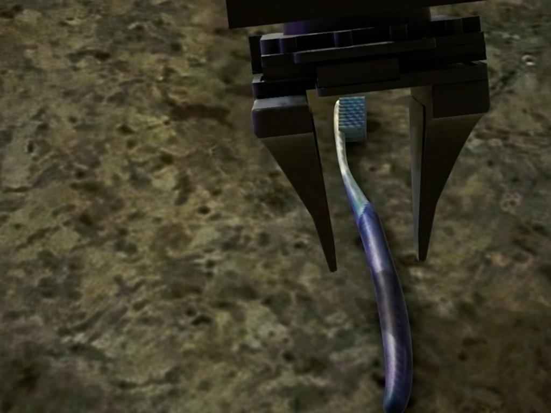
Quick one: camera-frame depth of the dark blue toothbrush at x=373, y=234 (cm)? 66.3 cm
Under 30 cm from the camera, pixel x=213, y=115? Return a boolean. False
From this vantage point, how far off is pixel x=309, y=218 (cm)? 68.5 cm
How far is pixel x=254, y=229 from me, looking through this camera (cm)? 68.0 cm
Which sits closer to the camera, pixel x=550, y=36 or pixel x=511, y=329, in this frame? Pixel x=511, y=329
